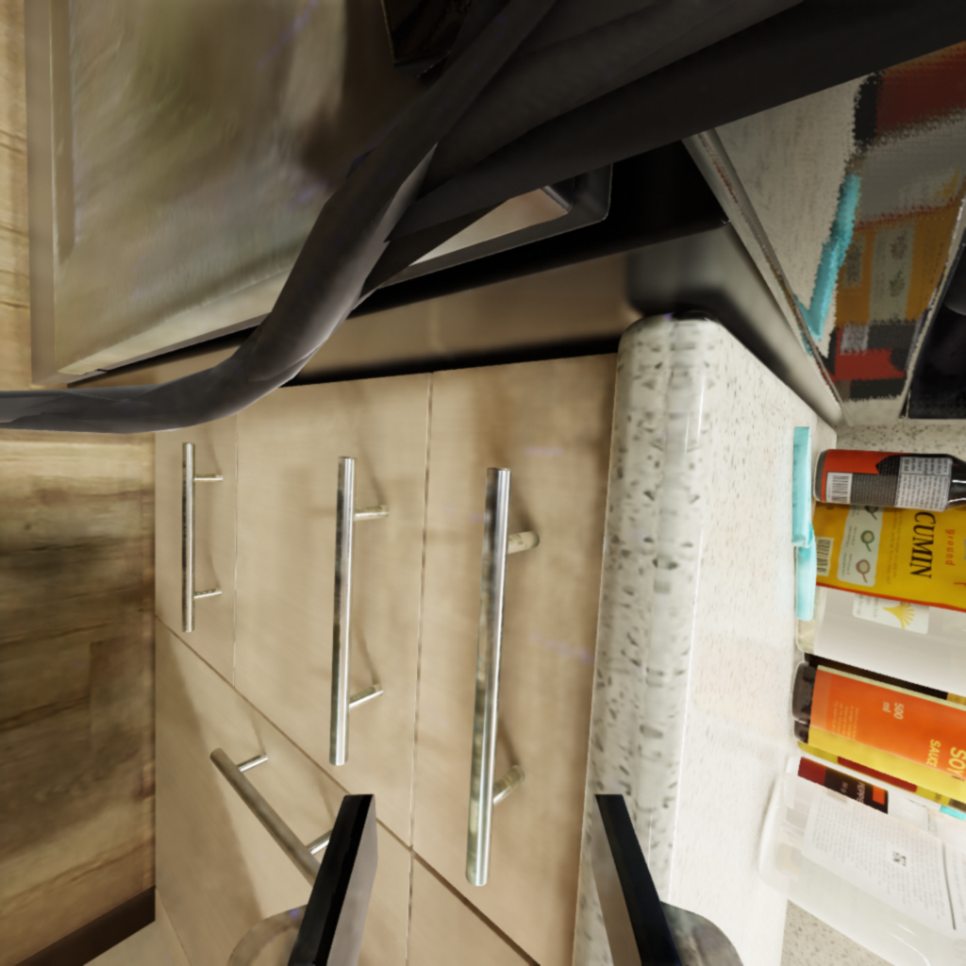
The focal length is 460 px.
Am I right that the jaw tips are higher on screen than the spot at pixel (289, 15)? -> No.
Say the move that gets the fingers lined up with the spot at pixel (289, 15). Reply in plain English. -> 6.0 cm left and 22.4 cm up in the tool frame.
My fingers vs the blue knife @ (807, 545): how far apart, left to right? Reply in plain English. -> Close to 24.9 cm right.
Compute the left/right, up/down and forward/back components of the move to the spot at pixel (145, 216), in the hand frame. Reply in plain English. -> 18.0 cm left, 20.5 cm up and 16.1 cm forward to get there.
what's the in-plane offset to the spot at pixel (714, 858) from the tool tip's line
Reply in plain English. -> 11.5 cm right and 11.7 cm down, roughly.
